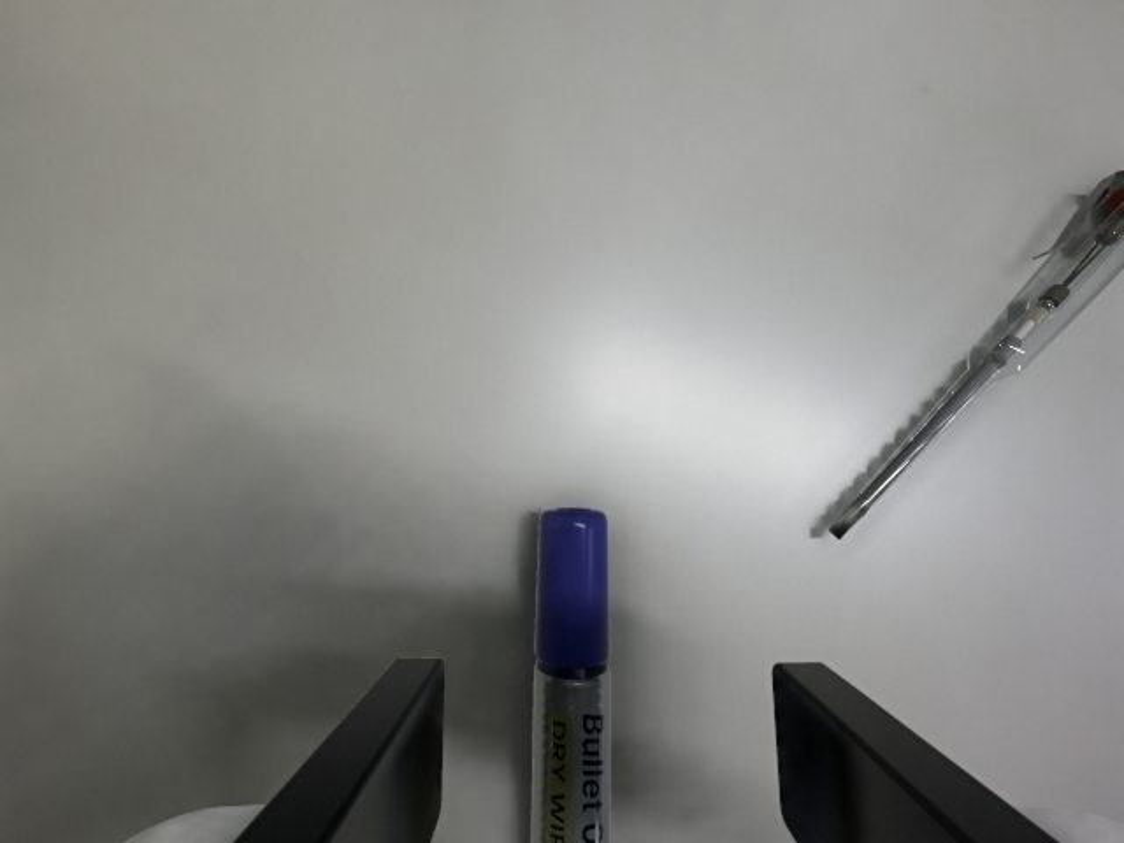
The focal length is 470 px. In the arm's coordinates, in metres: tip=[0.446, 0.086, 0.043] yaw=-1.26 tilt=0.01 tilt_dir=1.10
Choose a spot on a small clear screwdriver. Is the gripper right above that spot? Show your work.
Small clear screwdriver: at (1059, 299)
Spot straight below the gripper: (591, 637)
Gap right in the image ~ 0.124 m
Gap up in the image ~ 0.084 m
Image right, in the arm's axes = (cos(yaw), sin(yaw)) = (cos(-1.26), sin(-1.26)) = (0.306, -0.952)
Image up, in the arm's axes = (-sin(yaw), cos(yaw)) = (0.952, 0.306)
Move = gap right * image right + gap up * image up = 0.124 * (0.306, -0.952) + 0.084 * (0.952, 0.306) = (0.118, -0.092) m
Target = tip + move = (0.446, 0.086) + (0.118, -0.092) = (0.564, -0.006) m
Distance to move = sqrt(0.118**2 + (-0.092)**2) = 0.150 m
Lined up (within 0.02 m)? 0.150 >= 0.02, so no
